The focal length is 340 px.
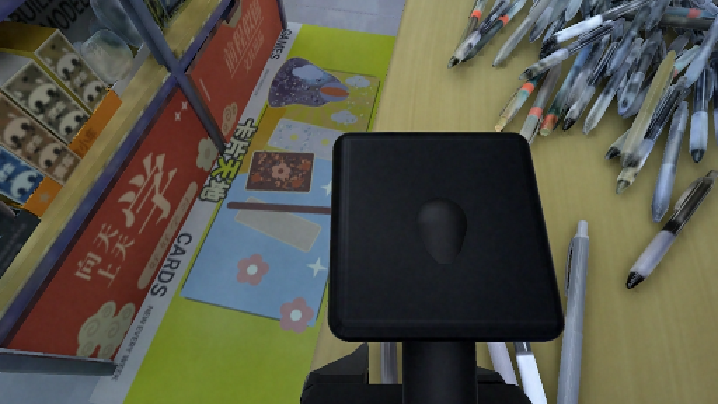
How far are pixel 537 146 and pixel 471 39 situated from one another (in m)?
0.13

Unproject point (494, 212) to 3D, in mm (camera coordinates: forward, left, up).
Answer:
(63, -25, -2)

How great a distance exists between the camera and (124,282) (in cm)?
89.0

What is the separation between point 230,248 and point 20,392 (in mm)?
618

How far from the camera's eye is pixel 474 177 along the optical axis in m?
0.07

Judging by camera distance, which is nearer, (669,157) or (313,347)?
(669,157)

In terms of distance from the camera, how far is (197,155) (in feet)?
3.59

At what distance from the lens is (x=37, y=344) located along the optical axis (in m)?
0.69

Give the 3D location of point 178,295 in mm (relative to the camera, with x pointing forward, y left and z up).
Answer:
(996, 531, -275)

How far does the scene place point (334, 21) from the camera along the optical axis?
5.280 ft

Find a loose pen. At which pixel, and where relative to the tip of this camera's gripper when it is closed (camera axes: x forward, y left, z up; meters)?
(523, 91), offset (0.132, -0.139, 0.186)

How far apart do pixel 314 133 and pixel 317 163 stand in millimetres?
137

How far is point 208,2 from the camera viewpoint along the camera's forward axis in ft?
3.34

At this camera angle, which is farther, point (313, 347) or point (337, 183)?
point (313, 347)

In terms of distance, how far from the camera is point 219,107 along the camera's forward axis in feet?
3.79

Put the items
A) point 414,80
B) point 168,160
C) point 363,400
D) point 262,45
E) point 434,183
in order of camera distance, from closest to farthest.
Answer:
point 434,183, point 363,400, point 414,80, point 168,160, point 262,45

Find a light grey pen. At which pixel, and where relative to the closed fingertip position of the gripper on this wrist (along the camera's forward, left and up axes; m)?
(577, 314), offset (0.037, -0.127, 0.009)

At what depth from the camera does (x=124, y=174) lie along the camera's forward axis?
82.3 cm

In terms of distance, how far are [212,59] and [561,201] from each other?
111.0 centimetres
